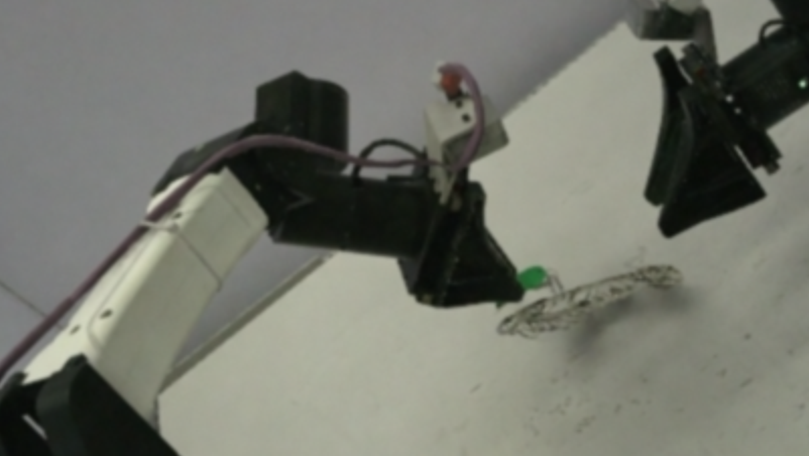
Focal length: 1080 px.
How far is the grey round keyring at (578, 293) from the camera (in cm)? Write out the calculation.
Real span ~ 13.9 cm
Edge pixels: (498, 325), (647, 266)
Span in the image = sqrt((647 - 498)**2 + (325 - 266)**2) = 160 px
Depth = focal length * real span / span in the image = 1080 * 13.9 / 160 = 93.8 cm
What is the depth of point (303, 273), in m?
1.403
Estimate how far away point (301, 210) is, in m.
0.761
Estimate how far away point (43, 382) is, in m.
0.570
